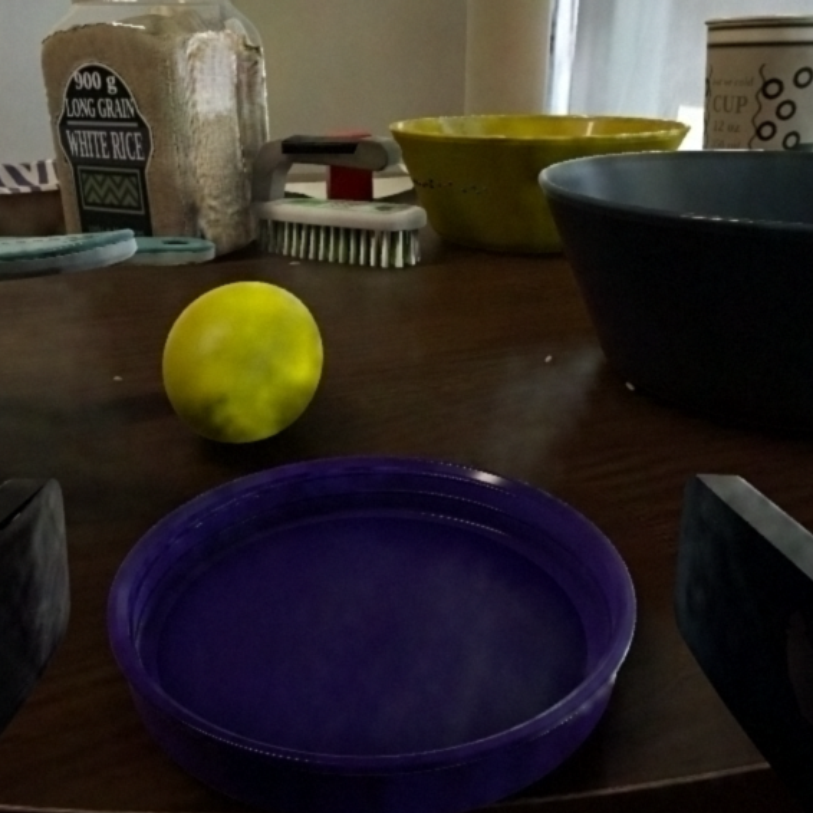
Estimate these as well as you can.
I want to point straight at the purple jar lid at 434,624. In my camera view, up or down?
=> down
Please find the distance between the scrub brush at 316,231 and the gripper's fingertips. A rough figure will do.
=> 37 centimetres
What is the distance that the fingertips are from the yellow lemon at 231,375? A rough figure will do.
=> 10 centimetres
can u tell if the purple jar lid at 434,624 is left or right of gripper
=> right
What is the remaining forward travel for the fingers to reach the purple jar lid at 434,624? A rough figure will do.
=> 3 centimetres
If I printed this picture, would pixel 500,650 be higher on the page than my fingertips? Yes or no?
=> no
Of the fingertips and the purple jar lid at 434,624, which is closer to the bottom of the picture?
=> the purple jar lid at 434,624
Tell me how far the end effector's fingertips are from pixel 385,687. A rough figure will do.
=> 4 centimetres
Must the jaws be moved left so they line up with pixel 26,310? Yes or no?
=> yes
